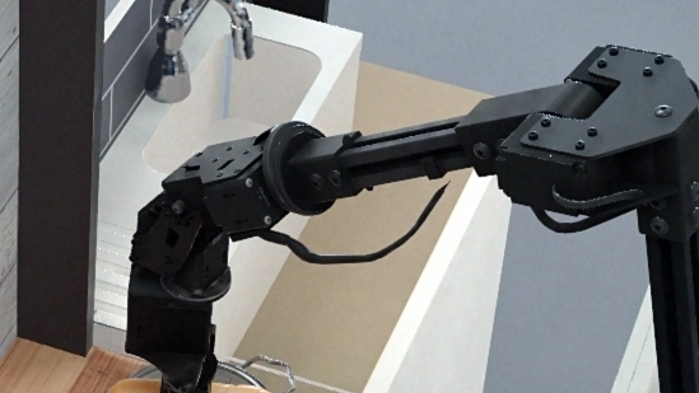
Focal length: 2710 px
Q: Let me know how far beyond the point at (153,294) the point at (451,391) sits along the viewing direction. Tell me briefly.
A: Around 0.56 metres, I think.
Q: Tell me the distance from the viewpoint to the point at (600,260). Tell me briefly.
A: Maybe 2.58 metres.
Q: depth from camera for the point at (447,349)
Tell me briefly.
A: Depth: 1.97 metres.
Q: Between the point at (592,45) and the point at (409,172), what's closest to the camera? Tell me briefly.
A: The point at (409,172), it seems.
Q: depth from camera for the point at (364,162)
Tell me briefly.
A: 1.35 metres or so.
